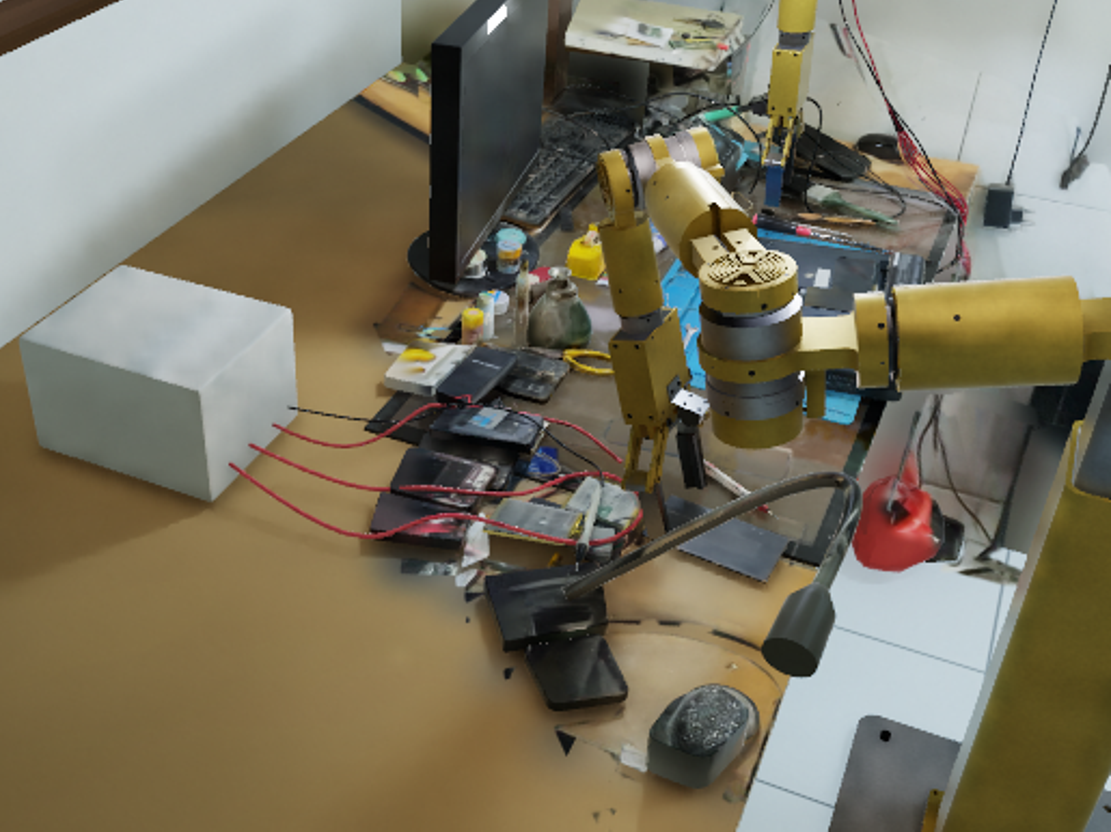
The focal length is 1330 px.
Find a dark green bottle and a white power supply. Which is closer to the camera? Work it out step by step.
Dark green bottle: at (568, 320), depth ≈ 167.8 cm
White power supply: at (132, 361), depth ≈ 141.0 cm
Compare the depths: 141.0 < 167.8
Closer to the camera: white power supply
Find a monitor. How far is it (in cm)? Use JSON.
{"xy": [482, 164], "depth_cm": 171.1}
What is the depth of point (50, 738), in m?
1.184
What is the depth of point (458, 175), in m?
1.620
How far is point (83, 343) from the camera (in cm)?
143.8
